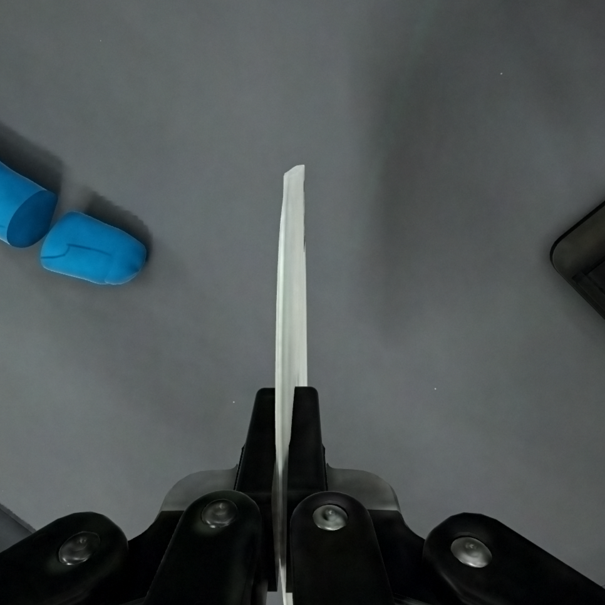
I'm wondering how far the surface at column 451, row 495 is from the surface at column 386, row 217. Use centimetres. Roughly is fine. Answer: 16cm.
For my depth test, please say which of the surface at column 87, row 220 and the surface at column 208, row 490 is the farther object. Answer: The surface at column 87, row 220.
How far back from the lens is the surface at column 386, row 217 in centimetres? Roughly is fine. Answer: 20cm.
